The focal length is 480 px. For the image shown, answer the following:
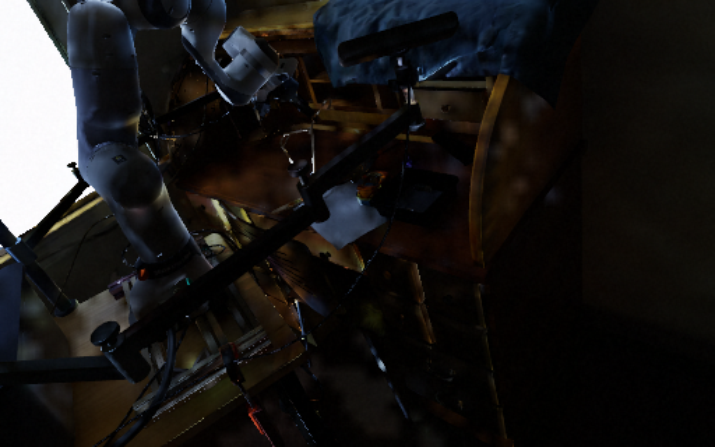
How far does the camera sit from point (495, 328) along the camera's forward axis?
1110mm

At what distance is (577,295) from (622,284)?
0.139 metres

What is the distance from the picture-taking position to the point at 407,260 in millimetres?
1109

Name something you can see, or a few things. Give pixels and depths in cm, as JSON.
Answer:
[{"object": "black tray", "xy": [422, 201], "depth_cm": 123.4}]

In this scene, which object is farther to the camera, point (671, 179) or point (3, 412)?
point (671, 179)

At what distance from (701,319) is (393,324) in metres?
0.923

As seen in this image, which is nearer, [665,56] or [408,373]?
[665,56]

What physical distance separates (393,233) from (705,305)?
0.972 metres

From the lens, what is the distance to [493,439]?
4.705 ft

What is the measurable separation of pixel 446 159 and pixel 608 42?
1.589ft

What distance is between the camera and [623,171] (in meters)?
1.304

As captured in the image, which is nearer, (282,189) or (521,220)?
(521,220)

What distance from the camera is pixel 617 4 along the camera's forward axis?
107.7 cm

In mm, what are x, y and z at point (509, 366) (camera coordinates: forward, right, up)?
(1223, 386, -365)

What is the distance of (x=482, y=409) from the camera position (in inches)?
53.01

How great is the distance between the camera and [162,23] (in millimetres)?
862

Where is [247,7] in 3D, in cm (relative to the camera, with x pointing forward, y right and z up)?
(187.1, -42.7, 84.1)

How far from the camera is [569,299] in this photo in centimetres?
150.0
